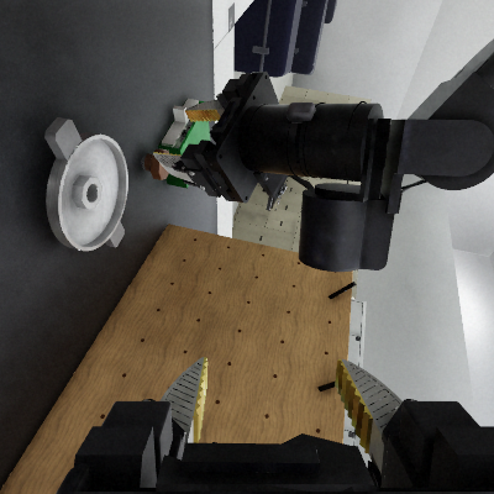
[INFO] jaw tips to the lid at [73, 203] forward along the gripper's pointing direction: 19.6 centimeters.
[INFO] left-right and up-down from the gripper axis to the lid: Left 18.3 centimeters; up 6.1 centimeters.
[INFO] closer_to_gripper the surface at [319, 238] or the surface at [476, 72]: The surface at [319, 238].
